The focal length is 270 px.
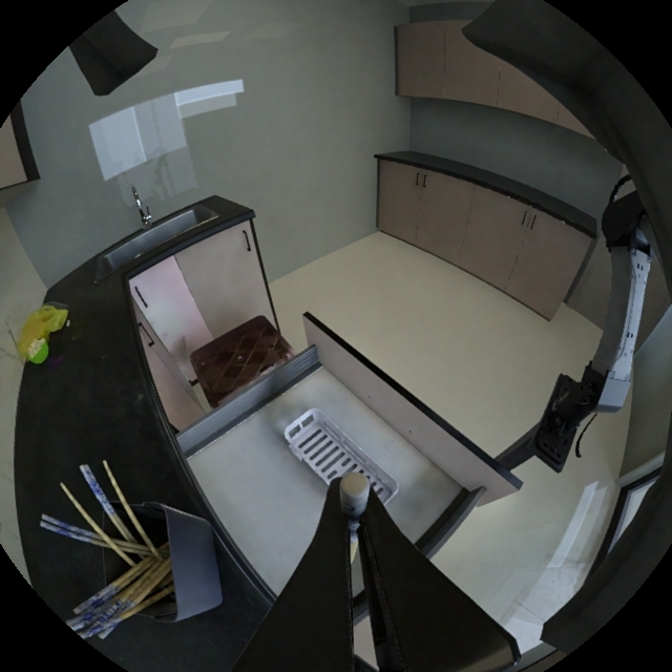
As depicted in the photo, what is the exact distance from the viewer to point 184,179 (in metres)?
1.230

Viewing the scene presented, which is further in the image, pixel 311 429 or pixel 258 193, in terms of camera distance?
pixel 258 193

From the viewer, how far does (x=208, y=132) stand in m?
1.147

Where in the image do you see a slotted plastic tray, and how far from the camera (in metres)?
(392, 489), 0.498 metres

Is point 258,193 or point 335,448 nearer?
point 335,448

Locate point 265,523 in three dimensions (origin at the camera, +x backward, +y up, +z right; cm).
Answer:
(-46.7, -39.6, -15.0)

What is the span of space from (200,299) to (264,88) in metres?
1.380

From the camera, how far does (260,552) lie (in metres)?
0.420

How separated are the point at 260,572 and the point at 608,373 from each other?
706mm

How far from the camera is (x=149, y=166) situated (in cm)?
104.1

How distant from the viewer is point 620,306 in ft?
0.787

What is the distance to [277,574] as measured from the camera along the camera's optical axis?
1.272 ft

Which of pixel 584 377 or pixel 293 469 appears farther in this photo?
pixel 293 469

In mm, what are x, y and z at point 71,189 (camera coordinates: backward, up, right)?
(-779, 760, -1371)

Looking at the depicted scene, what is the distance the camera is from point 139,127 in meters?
0.859

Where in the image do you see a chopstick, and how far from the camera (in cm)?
[141,569], 18.4 cm

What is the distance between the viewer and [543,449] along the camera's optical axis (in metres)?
0.336

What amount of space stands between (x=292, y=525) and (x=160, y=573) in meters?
0.319

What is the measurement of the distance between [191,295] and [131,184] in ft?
2.559
